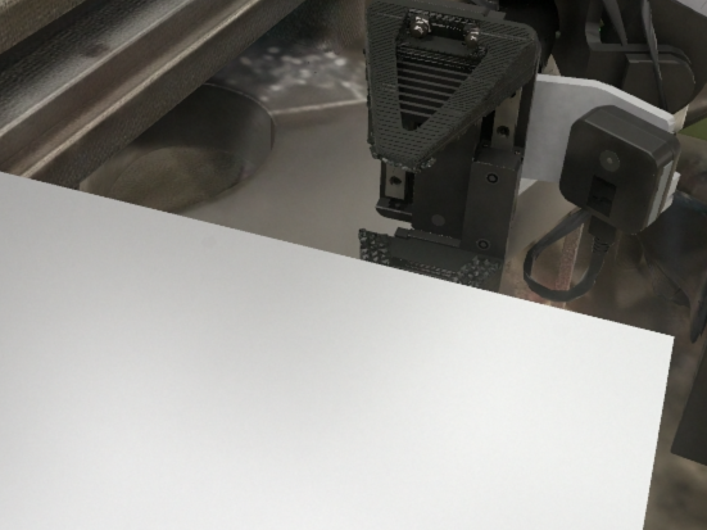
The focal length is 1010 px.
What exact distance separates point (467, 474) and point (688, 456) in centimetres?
139.2

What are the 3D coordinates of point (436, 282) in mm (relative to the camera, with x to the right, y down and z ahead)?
(29, 6, 344)

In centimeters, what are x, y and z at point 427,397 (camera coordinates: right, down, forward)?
(2.3, 4.1, 31.2)

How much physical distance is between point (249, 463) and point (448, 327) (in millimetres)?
80

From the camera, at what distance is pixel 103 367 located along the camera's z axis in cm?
32.2

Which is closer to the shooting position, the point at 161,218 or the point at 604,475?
the point at 604,475

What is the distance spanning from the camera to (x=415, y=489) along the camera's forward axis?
0.290 meters

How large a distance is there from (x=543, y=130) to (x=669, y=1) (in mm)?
93

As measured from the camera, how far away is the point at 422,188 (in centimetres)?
45.4

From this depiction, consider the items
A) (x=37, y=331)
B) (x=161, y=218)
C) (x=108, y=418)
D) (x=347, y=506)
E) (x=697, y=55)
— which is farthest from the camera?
(x=697, y=55)

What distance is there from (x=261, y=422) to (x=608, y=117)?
193 mm

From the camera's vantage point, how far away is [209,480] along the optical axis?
29.4cm

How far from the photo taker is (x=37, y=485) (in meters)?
0.294

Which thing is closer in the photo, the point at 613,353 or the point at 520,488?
the point at 520,488

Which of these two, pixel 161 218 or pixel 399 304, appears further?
pixel 161 218

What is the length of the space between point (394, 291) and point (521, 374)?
0.053 meters

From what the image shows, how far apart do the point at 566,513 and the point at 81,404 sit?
0.149 meters

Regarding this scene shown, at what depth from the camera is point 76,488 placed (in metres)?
0.293

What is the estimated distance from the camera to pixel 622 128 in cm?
39.5

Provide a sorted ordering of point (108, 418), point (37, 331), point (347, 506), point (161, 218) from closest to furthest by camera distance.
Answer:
point (347, 506)
point (108, 418)
point (37, 331)
point (161, 218)

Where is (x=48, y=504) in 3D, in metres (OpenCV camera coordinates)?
(-0.086, 0.068, 0.289)

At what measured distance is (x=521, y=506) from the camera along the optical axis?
28.6cm

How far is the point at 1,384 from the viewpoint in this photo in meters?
0.318
